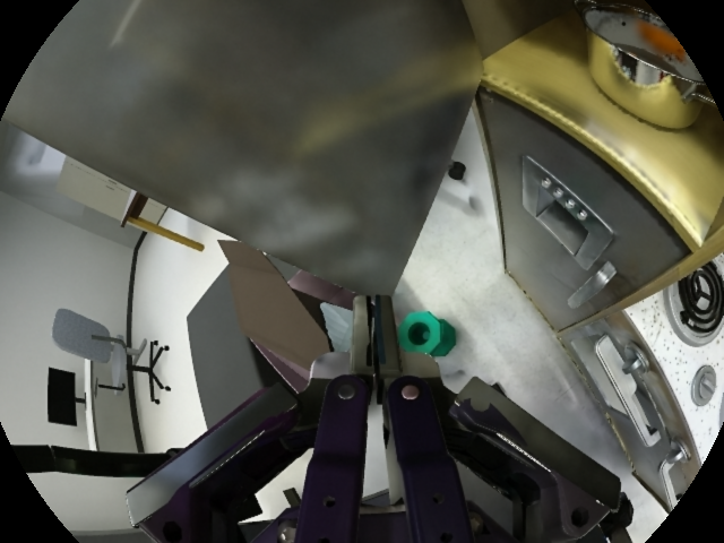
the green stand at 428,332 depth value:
770 mm
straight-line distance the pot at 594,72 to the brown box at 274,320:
616 mm
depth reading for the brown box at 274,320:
529 mm
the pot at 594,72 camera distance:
121 mm
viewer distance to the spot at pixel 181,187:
62 mm
